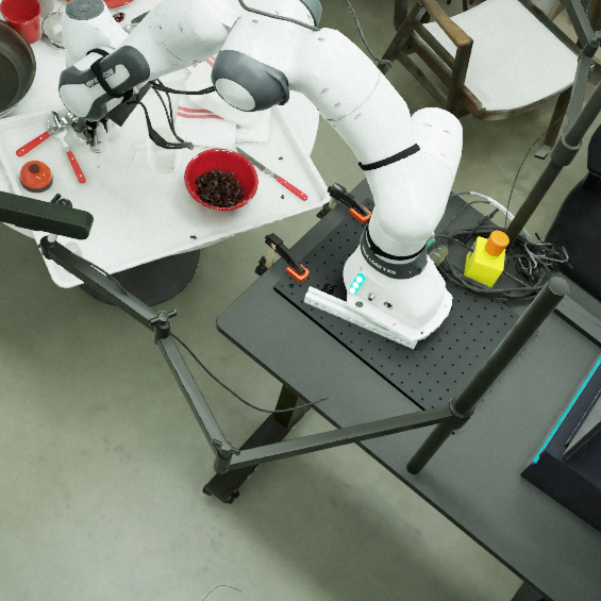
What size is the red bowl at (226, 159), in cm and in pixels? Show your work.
Physical size ≈ 16.3 cm
Opposite edges: (184, 179), (258, 179)
Size in pixels = 258 - 184 = 74 px
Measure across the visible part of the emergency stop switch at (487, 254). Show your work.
Physical size ≈ 11.2 cm
Opposite edges: (476, 280), (499, 230)
Size in pixels = √((499 - 476)² + (280 - 230)²) = 55 px
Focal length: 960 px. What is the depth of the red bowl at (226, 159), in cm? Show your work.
Depth = focal length · physical size / size in pixels = 960 · 16.3 / 74 = 211.5 cm
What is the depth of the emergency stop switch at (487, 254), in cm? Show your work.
Depth = focal length · physical size / size in pixels = 960 · 11.2 / 55 = 195.5 cm
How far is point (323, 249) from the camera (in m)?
1.95
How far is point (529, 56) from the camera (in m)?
3.01
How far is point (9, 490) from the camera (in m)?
2.53
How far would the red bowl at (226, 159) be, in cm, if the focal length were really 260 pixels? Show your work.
Depth = focal length · physical size / size in pixels = 260 · 16.3 / 74 = 57.3 cm
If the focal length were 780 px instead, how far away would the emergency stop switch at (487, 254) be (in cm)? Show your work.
Depth = focal length · physical size / size in pixels = 780 · 11.2 / 55 = 158.8 cm
